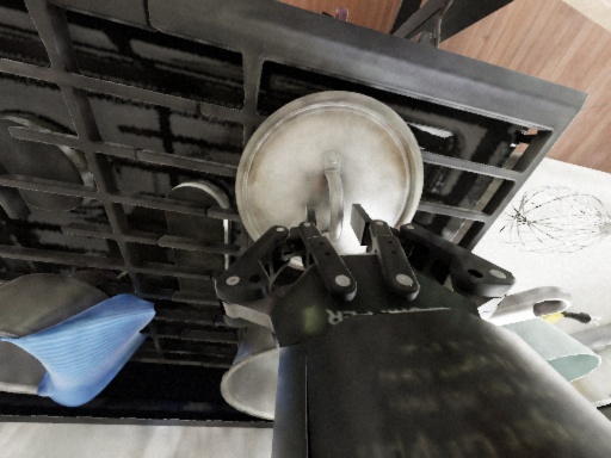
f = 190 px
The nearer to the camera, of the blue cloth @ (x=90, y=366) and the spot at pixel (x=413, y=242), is the spot at pixel (x=413, y=242).
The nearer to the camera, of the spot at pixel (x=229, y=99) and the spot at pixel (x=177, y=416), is the spot at pixel (x=229, y=99).
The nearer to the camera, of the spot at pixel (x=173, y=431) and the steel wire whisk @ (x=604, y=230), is the steel wire whisk @ (x=604, y=230).
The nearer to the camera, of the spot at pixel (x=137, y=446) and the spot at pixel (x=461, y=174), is the spot at pixel (x=461, y=174).
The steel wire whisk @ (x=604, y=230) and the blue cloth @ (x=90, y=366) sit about 67.7 cm from each other.
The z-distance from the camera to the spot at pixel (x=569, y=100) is 16.7 cm.
